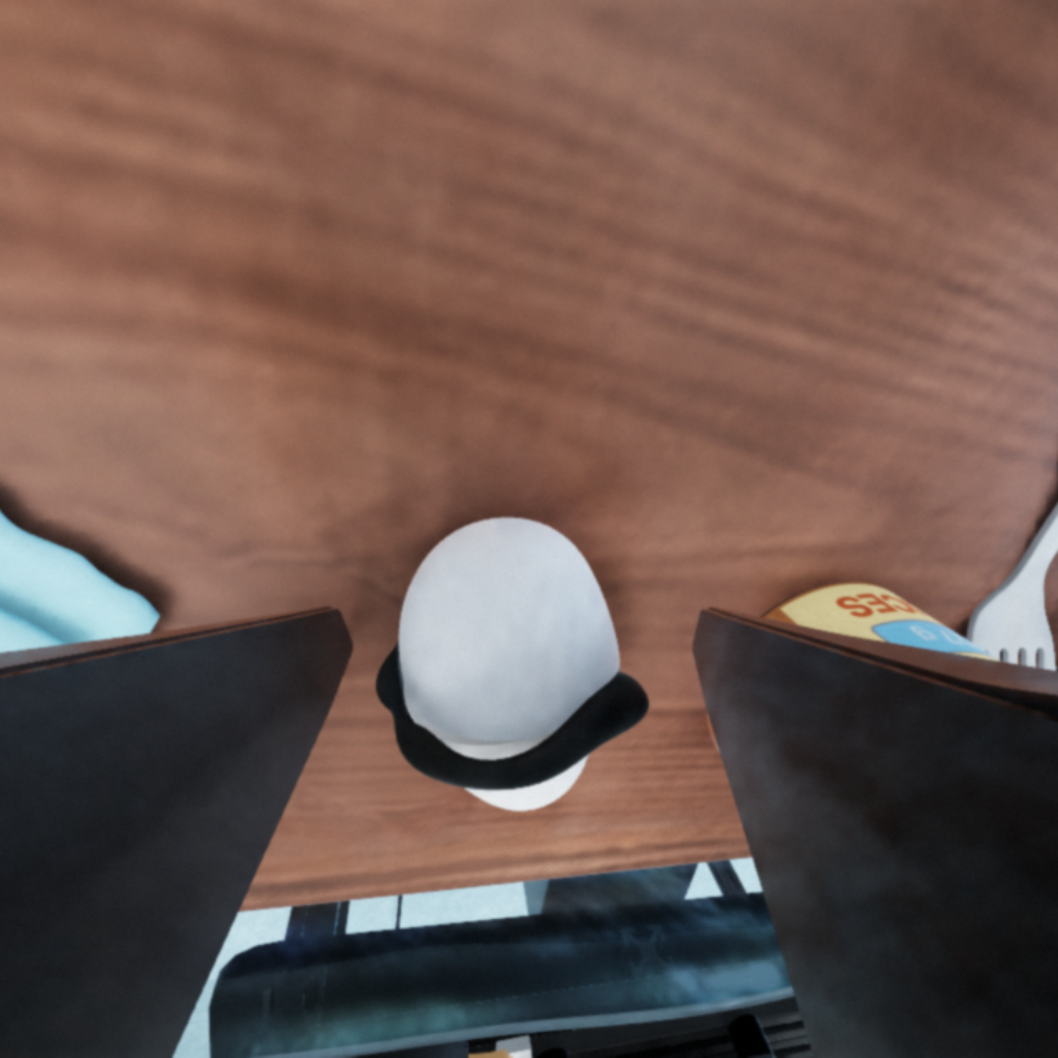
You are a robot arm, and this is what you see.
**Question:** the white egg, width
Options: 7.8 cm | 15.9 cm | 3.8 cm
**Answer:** 3.8 cm

